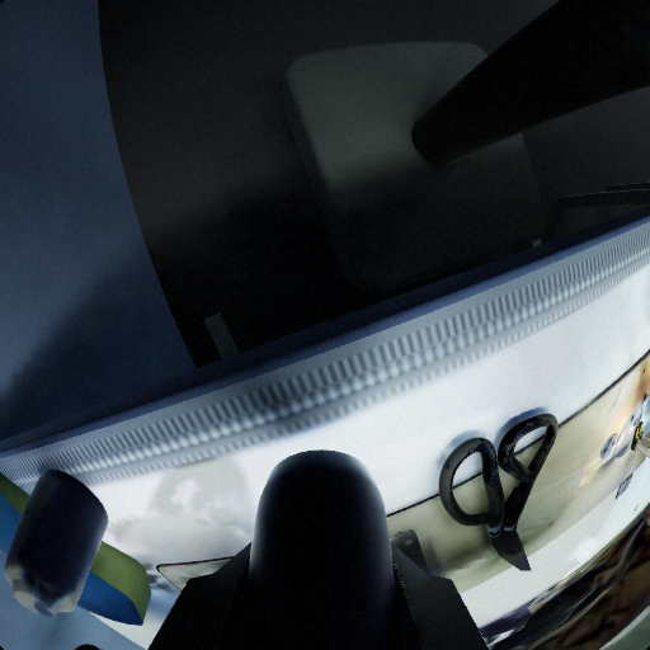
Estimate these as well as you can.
Prompt: What's the depth to the large black scissors at (503, 513), in cm?
Response: 17.4 cm.

Prompt: Hey, which is nearer the camera, the tapered cylinder at (72, 530) or pixel (404, 235)?
Response: The tapered cylinder at (72, 530).

Prompt: How far away from the viewer does pixel (636, 420) sit, in cm?
Response: 19.8 cm.

Prompt: I'm trying to figure out how much farther back pixel (597, 216) is than pixel (206, 33). Any idea, in cm?
Response: 29.5 cm.

Prompt: Pixel (493, 41) vs pixel (495, 512): is the first one nearer the camera?
Response: No.

Prompt: Work out how far pixel (530, 470) is from the camera's viewpoint. Answer in cm.
Response: 17.1 cm.

Prompt: Please compute the straight-line distance between the tapered cylinder at (72, 530) and the large black scissors at (503, 513). Answer in cm.
Response: 28.2 cm.

